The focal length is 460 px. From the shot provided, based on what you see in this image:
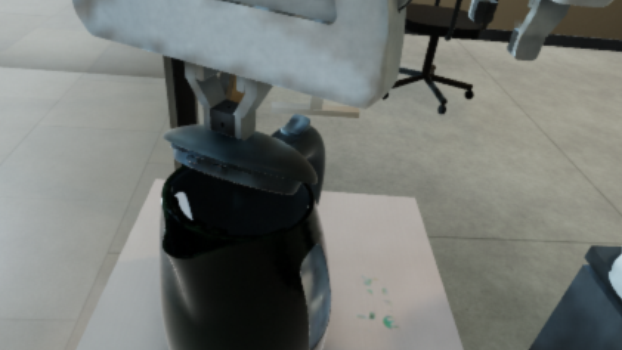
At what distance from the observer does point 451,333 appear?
502 millimetres

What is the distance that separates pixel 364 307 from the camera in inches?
20.52

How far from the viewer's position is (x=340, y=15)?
0.225 m

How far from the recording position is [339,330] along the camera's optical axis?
1.611ft

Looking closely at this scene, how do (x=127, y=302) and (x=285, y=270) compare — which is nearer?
(x=285, y=270)

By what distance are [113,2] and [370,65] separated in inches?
6.27

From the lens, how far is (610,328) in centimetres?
56.5

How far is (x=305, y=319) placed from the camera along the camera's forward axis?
36.3 cm

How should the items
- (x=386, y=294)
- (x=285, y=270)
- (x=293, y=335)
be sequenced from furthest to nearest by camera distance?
(x=386, y=294)
(x=293, y=335)
(x=285, y=270)

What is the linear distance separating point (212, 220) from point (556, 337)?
550 millimetres

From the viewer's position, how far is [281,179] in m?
0.300

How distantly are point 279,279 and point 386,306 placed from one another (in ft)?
0.796

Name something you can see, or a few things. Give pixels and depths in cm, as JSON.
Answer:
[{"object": "black kettle", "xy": [247, 254], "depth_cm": 30.5}]

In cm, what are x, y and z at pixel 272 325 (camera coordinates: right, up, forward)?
(-3.0, -11.7, 34.4)

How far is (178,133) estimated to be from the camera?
302mm

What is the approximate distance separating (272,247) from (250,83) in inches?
4.32

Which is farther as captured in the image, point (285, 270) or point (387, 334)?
point (387, 334)

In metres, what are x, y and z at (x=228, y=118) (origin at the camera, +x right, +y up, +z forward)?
(-0.053, 0.034, 0.294)
